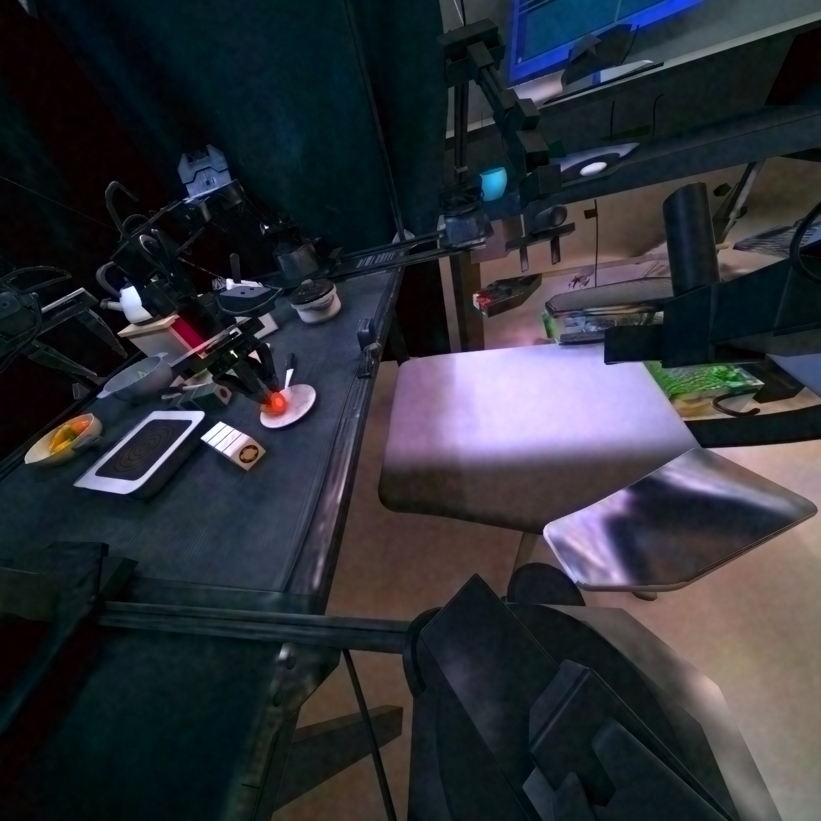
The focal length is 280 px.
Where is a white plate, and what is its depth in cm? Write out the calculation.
Pixel: (295, 396)
Edge pixels: (267, 427), (309, 385)
Span in the image = sqrt((309 - 267)^2 + (427 - 385)^2) = 59 px
Real span: about 9.9 cm
Depth = focal length * real span / span in the image = 280 * 9.9 / 59 = 47.0 cm
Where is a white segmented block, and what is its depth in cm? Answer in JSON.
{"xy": [249, 448], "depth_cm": 39.4}
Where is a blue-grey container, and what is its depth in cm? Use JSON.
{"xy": [145, 390], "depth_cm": 59.3}
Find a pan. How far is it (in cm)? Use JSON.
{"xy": [93, 439], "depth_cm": 48.5}
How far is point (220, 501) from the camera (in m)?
0.373
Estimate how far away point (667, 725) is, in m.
0.114
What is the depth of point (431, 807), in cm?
15.3
